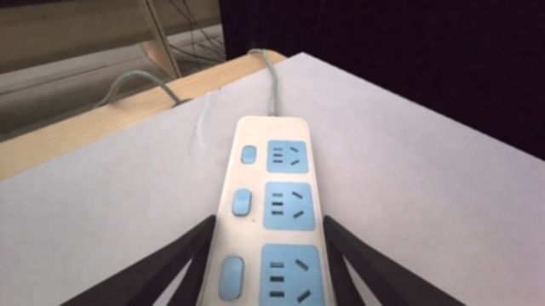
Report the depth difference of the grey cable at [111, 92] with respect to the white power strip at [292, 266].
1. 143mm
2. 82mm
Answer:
1. 143mm
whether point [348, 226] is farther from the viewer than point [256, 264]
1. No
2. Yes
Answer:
2. Yes
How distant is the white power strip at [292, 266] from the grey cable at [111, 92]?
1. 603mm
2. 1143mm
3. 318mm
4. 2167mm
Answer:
3. 318mm
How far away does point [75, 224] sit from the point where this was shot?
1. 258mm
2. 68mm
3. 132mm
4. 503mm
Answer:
3. 132mm
